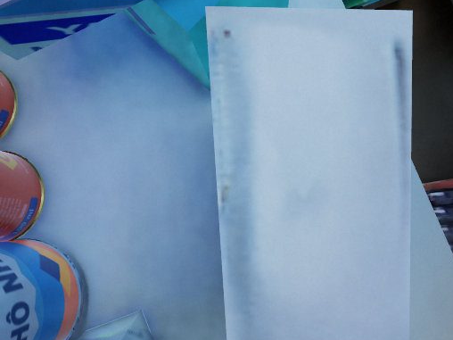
Q: Could you tell me the side and height adjustment to line the gripper up with point column 375, row 205 in millimeters?
A: Correction is 18 millimetres to the right and 18 millimetres up.
Q: Could you tell me the side and height adjustment to line the gripper up with the white carton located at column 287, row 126 in millimeters?
A: Correction is 7 millimetres to the left and 40 millimetres up.
Q: Could you tell me the side and height adjustment to line the gripper up with point column 263, row 45 in millimeters?
A: Correction is 15 millimetres to the left and 62 millimetres up.
Q: How far across, left or right, is point column 20, row 161 from the jaws in millimeters?
A: From here, 158 millimetres to the left.
Q: Along the approach axis only, how far from the fingertips to the white carton in millimeters?
A: 39 millimetres from the fingertips.
Q: How far should I advance the hand so its fingertips are level with point column 375, row 205 in millimeters?
A: That'd be 30 millimetres.
